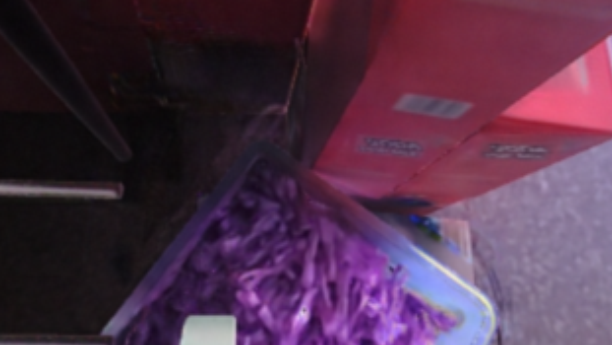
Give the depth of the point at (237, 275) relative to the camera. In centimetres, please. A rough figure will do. 50 cm.
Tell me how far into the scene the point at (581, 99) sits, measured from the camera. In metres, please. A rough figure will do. 0.40 m.
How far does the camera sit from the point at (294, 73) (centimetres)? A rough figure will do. 75 cm.
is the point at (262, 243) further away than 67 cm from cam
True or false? False.
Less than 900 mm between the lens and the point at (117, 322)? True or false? True.
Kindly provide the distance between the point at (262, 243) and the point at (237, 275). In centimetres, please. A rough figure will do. 4 cm.
